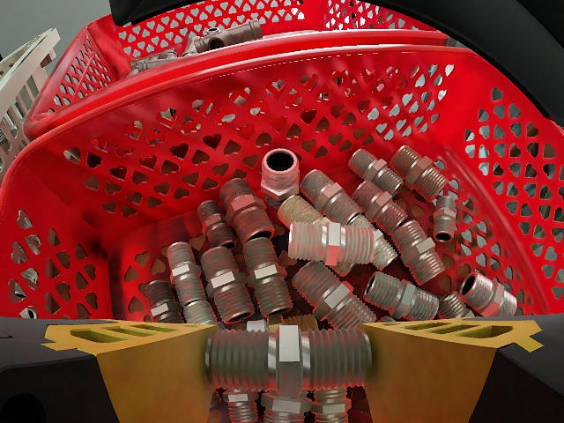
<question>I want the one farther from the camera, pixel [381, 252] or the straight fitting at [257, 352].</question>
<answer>The more distant is pixel [381, 252].</answer>
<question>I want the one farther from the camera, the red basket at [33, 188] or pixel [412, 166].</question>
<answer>The more distant is pixel [412, 166].</answer>
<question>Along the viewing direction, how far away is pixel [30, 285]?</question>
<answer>It's roughly 121 mm from the lens.</answer>
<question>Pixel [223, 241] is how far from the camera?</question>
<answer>Looks like 153 mm.</answer>
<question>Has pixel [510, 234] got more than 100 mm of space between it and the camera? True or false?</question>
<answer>True.</answer>
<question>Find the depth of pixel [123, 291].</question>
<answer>Roughly 151 mm.</answer>
